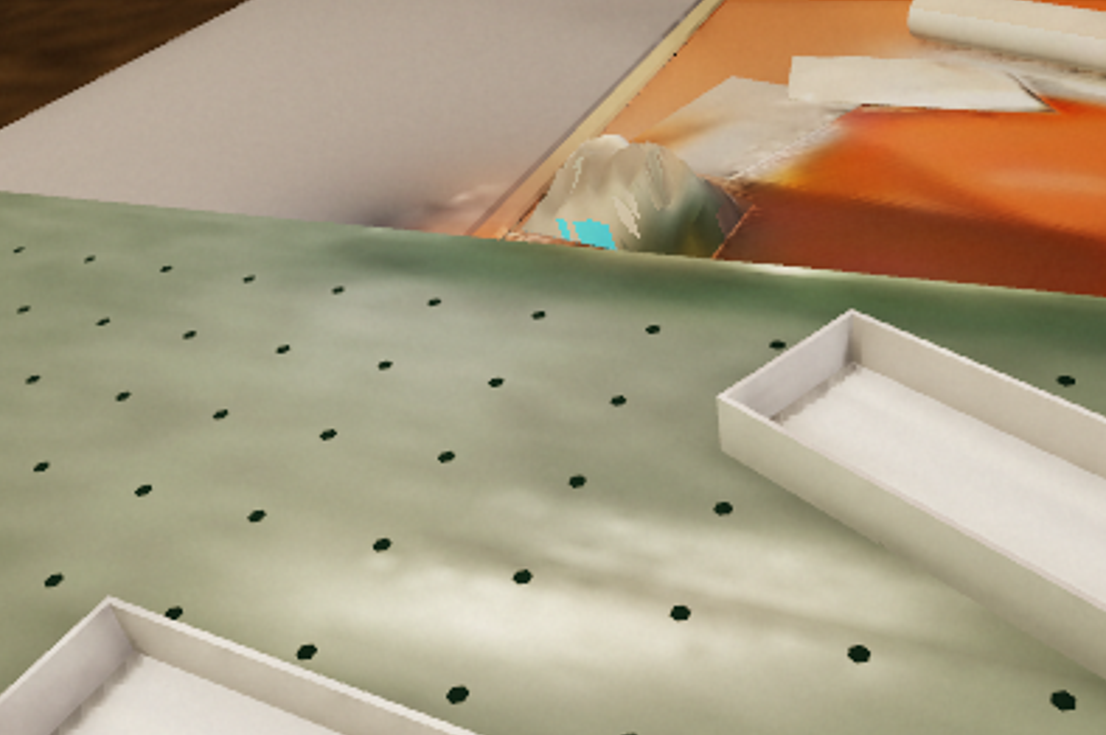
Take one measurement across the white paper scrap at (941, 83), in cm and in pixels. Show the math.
Physical size ≈ 12.7 cm
Endpoints: (789, 75), (1029, 89)
Size in the image = sqrt((1029 - 789)^2 + (89 - 75)^2) = 240 px
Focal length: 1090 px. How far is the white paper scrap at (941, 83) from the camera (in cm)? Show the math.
Distance from the camera = focal length * physical size / size in the image = 1090 * 12.7 / 240 = 57.7 cm
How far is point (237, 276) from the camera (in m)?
0.417
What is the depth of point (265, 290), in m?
0.405
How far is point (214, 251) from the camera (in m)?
0.438
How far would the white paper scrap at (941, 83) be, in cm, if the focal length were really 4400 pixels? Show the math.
Distance from the camera = focal length * physical size / size in the image = 4400 * 12.7 / 240 = 232.8 cm
